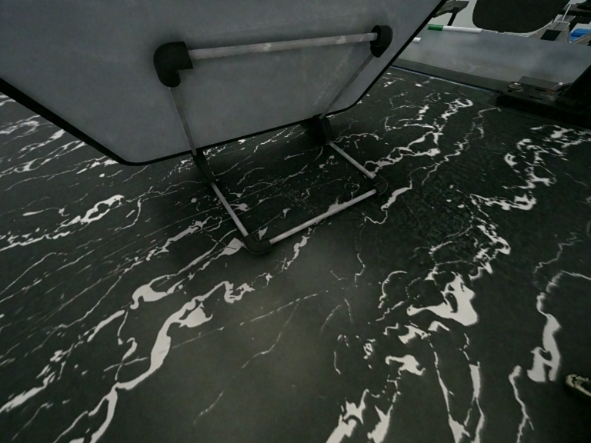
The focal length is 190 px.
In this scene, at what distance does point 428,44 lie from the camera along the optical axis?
523 millimetres

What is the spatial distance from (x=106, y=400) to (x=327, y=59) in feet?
0.964

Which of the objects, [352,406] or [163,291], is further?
[163,291]

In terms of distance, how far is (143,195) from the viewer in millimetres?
220

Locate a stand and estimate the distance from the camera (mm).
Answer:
(168,59), 105 mm

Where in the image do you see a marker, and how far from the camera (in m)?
(477, 31), 0.567 m

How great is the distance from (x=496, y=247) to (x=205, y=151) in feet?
1.103

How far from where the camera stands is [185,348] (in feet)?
0.439

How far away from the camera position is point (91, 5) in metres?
0.081

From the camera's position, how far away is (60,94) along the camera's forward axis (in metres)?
0.111

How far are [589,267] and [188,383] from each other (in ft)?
1.044

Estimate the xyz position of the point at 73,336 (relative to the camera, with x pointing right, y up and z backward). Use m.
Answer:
(-0.160, -0.083, -0.140)

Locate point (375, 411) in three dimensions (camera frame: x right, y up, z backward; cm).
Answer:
(4.6, -11.1, -11.3)

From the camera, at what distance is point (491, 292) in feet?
0.492

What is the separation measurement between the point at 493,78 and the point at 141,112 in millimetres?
596

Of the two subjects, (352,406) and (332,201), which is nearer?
(352,406)

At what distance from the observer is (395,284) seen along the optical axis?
0.155m

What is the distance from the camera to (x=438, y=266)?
0.535 feet

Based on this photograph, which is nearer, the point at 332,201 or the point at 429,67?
the point at 332,201
